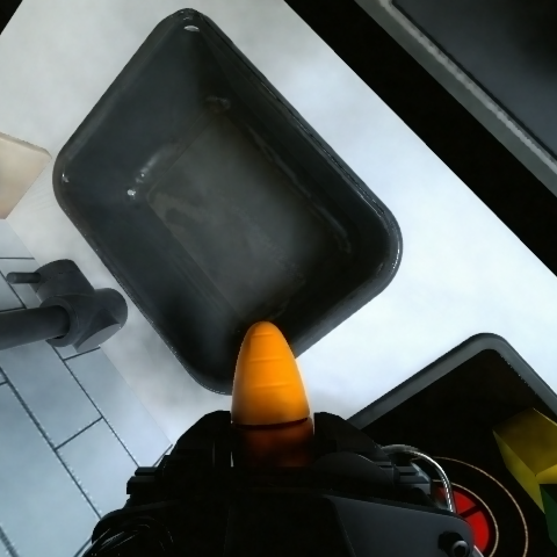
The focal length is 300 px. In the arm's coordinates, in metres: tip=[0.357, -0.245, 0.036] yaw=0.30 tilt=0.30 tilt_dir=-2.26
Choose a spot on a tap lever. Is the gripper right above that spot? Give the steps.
Tap lever: at (58, 265)
Where the gripper would land: (275, 424)
Error right in the image ~ -0.162 m
Error up in the image ~ 0.078 m
Image right, in the arm's axes = (cos(yaw), sin(yaw)) = (cos(0.30), sin(0.30)) = (0.955, 0.296)
Image up, in the arm's axes = (-sin(yaw), cos(yaw)) = (-0.296, 0.955)
Move = error right * image right + error up * image up = -0.162 * (0.955, 0.296) + 0.078 * (-0.296, 0.955) = (-0.178, 0.027) m
Target = tip + move = (0.357, -0.245) + (-0.178, 0.027) = (0.179, -0.218) m
Distance to move = sqrt((-0.178)**2 + 0.027**2) = 0.180 m
Lined up (within 0.02 m)? 0.180 >= 0.02, so no
